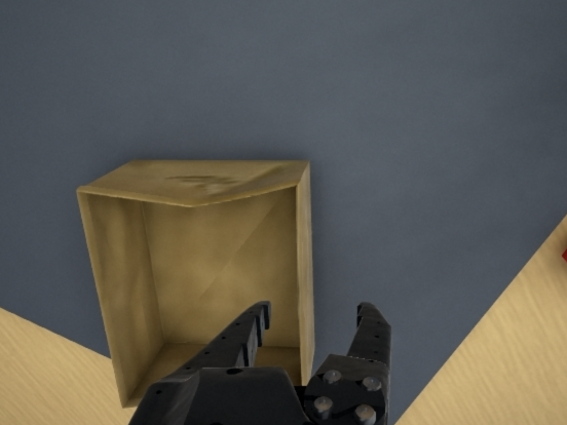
gap fingertips the point at x=250, y=218: 8.1 centimeters
the point at x=320, y=101 depth estimate: 23.0 centimeters
left-right and up-down from the tool axis to the point at x=320, y=101: 0.8 centimeters to the right; 8.2 centimeters up
